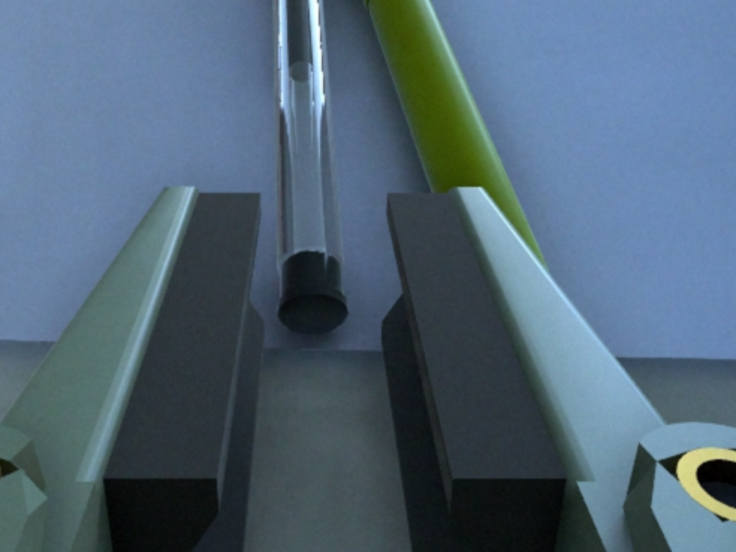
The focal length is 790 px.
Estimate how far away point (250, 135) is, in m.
0.138
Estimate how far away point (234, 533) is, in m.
0.070
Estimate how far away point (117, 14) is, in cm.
16.1
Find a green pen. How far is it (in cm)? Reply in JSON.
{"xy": [407, 18], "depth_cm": 14.1}
